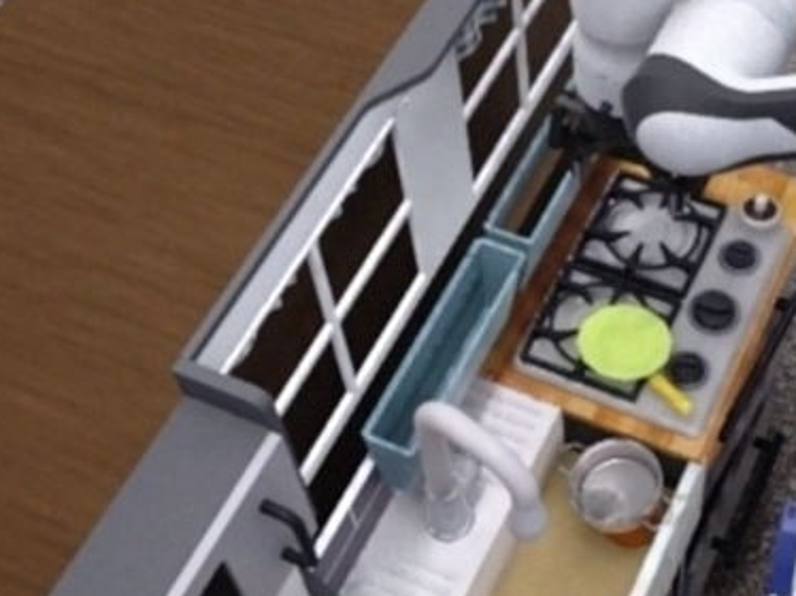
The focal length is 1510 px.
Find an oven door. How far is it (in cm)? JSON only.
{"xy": [748, 460], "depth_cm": 201.8}
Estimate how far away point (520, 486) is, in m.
1.295
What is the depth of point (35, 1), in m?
1.637
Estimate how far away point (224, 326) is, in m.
1.062
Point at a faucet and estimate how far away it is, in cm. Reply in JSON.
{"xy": [488, 450], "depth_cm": 129.2}
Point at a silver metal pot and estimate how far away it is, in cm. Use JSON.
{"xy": [624, 499], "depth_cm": 157.2}
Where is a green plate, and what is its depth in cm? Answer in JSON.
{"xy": [635, 330], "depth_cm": 161.0}
